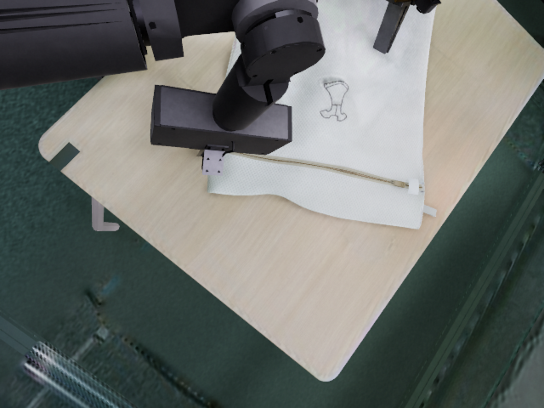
Who's farther from the camera here, the spot at pixel (416, 30) or the spot at pixel (26, 78)? Answer in a sentence.
Answer: Comparing the spot at pixel (26, 78) and the spot at pixel (416, 30), the more distant object is the spot at pixel (416, 30).
How distant is the spot at pixel (326, 123) from the spot at pixel (416, 30)? Answer in a sentence.
Answer: The direct distance between the spot at pixel (416, 30) and the spot at pixel (326, 123) works out to 26.7cm.
Estimate depth: the spot at pixel (57, 48). Answer in a sentence.
Answer: The depth at the spot at pixel (57, 48) is 17.6cm.
What's the camera depth reading for the spot at pixel (317, 116)? Answer in a sentence.
Answer: The depth of the spot at pixel (317, 116) is 52.3cm.
What depth would a depth sensor at the camera report for the spot at pixel (325, 79)? Answer in a sentence.
Answer: The distance between the camera and the spot at pixel (325, 79) comes out to 52.5cm.
